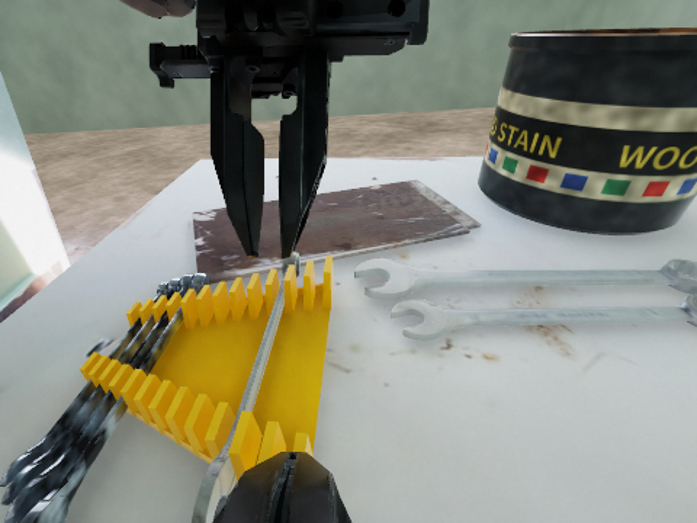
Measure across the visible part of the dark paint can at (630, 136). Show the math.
True size ≈ 12.9 cm
Endpoints: (630, 29), (630, 234)
Size in the image = 234 - 29 = 205 px
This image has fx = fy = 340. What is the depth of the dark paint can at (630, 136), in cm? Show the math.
Depth = focal length * true size / size in the image = 340 * 12.9 / 205 = 21.4 cm
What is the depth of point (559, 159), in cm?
23.1
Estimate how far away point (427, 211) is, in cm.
26.9
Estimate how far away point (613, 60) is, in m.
0.193
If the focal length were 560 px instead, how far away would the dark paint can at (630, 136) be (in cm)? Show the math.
Depth = focal length * true size / size in the image = 560 * 12.9 / 205 = 35.2 cm
